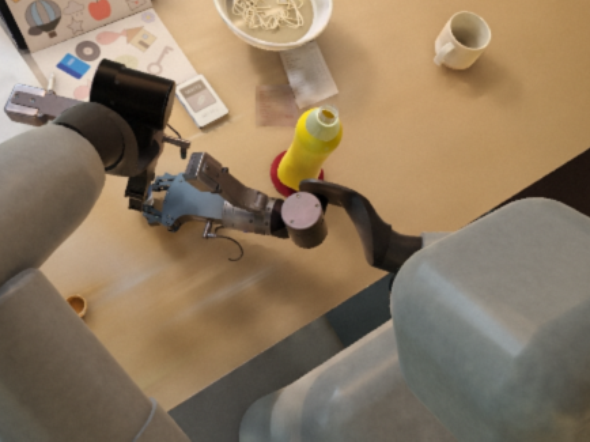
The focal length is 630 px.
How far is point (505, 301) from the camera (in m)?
0.331
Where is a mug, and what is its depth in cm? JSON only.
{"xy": [462, 38], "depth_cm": 124.2}
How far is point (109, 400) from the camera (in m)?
0.404
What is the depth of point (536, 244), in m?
0.365
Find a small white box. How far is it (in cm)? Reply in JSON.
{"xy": [199, 105], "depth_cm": 105.4}
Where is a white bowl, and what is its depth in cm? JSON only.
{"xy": [282, 7], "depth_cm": 110.2}
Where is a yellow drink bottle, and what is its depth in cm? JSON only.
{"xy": [322, 135], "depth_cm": 88.1}
